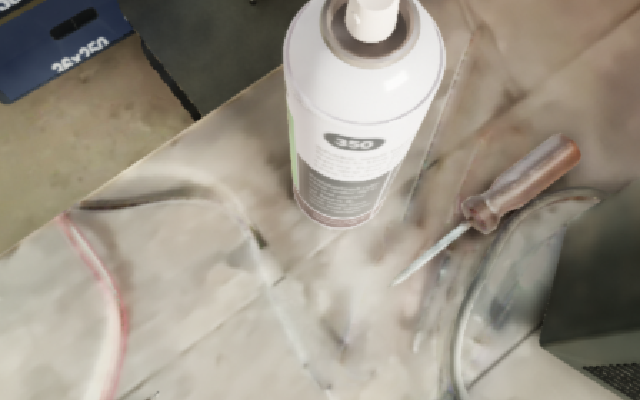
Is the spot at pixel (500, 185) located more distant from the camera compared to the spot at pixel (412, 43)? Yes or no? Answer: yes
Is the screwdriver at (530, 173) more distant from the camera than 50 cm? Yes or no? Answer: no
Estimate the distance from the camera to the spot at pixel (356, 197). Reply in plain English. Answer: Maybe 27.6 cm.
what depth is the spot at pixel (599, 216) at
Reply in plain English. Answer: Its depth is about 29.7 cm.
How far does the spot at pixel (255, 12) lie from the point of view of this shot? Reply in plain English. Answer: Around 89.0 cm.
